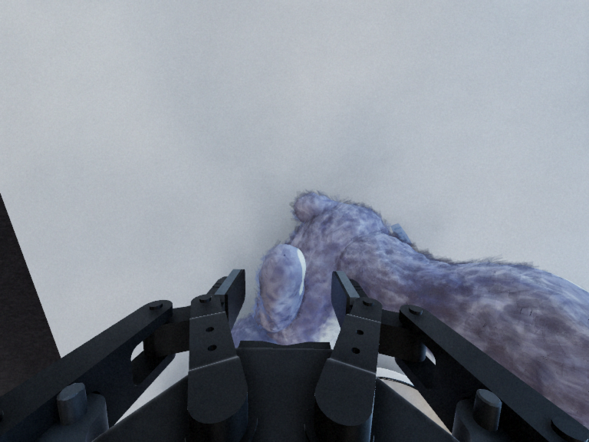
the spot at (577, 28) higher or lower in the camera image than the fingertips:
Higher.
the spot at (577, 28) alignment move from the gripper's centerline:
Right 267 mm; up 208 mm.
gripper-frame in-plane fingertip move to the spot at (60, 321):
Left 316 mm; down 121 mm.
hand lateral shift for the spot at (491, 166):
Right 209 mm.
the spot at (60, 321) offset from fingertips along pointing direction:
149 mm.
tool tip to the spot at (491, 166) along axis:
101 mm.
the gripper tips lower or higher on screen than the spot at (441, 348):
Higher.
